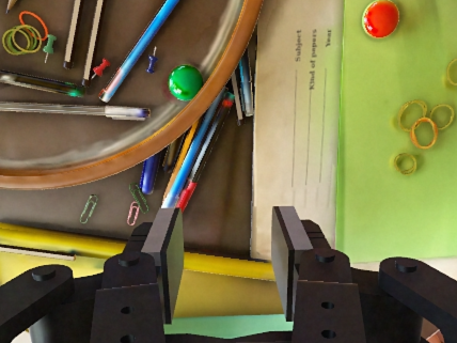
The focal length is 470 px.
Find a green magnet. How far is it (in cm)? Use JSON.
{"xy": [187, 84], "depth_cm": 40.3}
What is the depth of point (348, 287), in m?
0.093
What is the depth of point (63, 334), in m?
0.109
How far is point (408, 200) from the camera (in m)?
0.461
